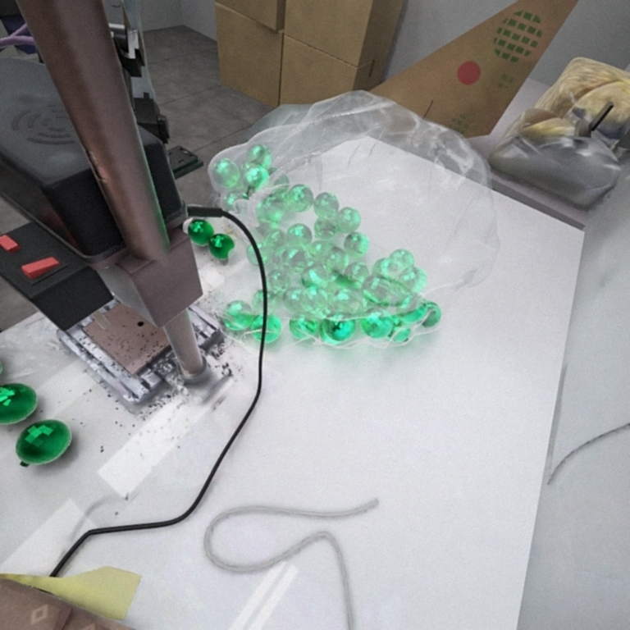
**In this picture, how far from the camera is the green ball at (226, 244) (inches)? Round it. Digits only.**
22

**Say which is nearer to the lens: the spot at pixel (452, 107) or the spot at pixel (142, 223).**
spot at pixel (142, 223)

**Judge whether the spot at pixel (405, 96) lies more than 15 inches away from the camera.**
yes

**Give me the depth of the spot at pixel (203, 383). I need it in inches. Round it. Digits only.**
18

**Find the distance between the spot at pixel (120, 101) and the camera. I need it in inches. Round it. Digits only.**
6

